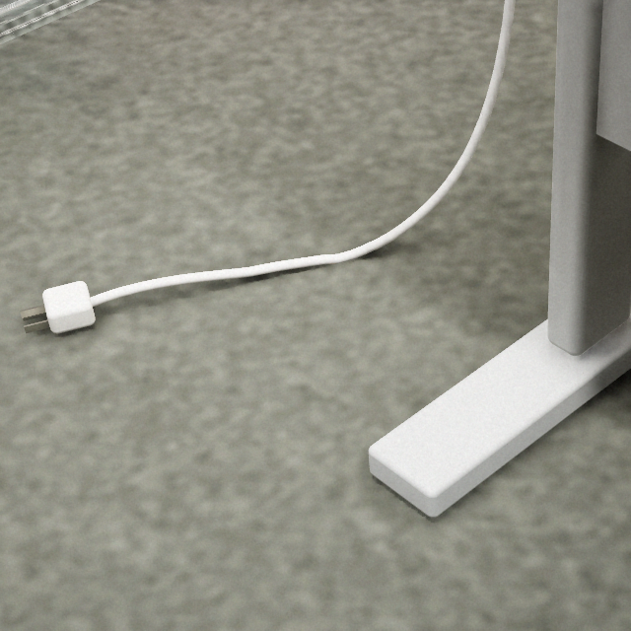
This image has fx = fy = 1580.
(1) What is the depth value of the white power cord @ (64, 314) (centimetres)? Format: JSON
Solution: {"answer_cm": 113.4}
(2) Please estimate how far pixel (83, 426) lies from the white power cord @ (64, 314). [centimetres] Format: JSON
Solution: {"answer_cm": 9.9}
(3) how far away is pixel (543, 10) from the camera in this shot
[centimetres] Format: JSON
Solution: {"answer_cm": 143.8}
